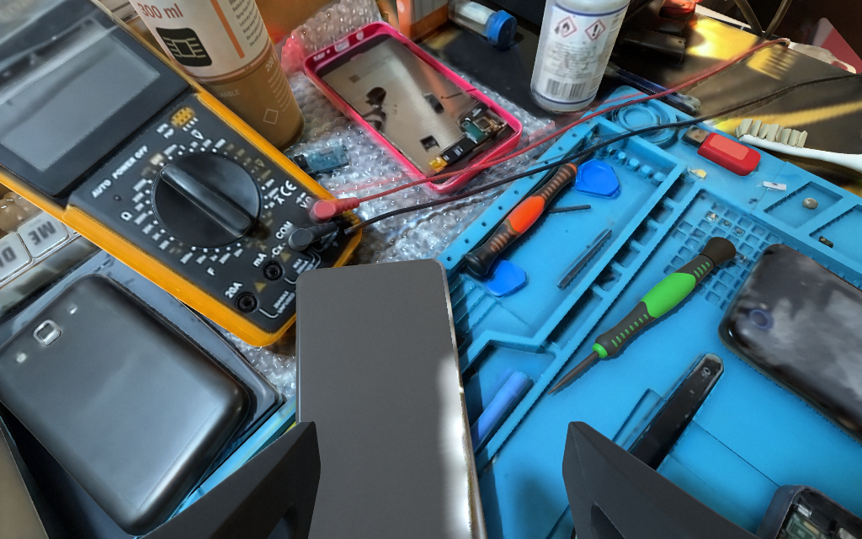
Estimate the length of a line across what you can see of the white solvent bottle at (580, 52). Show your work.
Real size ~ 4.6 cm
Opposite edges: (537, 45), (609, 58)
Apparent size = sqrt((609 - 537)**2 + (58 - 45)**2) = 73 px
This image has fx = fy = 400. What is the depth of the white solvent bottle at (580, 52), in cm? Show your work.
Distance from the camera = focal length * real size / apparent size = 400 * 4.6 / 73 = 25.2 cm
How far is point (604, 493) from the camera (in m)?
0.065
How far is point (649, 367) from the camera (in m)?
0.198
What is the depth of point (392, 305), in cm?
19.0
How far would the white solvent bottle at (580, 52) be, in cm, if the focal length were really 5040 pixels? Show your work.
Distance from the camera = focal length * real size / apparent size = 5040 * 4.6 / 73 = 317.6 cm
